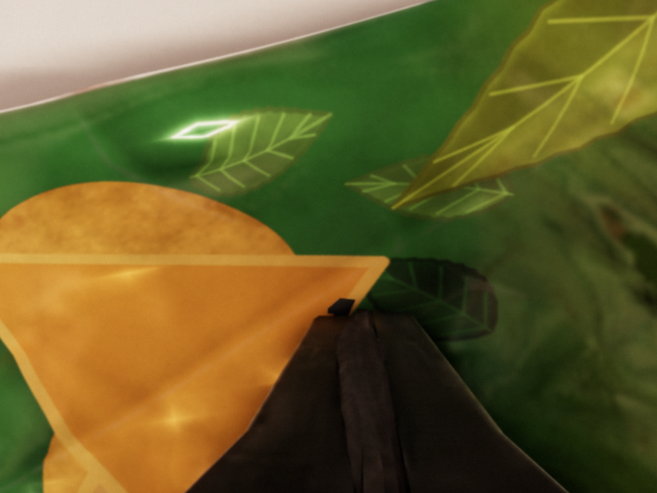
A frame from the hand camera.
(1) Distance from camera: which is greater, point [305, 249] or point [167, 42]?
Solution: point [167, 42]
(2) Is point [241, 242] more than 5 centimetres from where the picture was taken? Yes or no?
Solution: yes
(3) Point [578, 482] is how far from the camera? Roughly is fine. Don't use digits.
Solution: eight centimetres
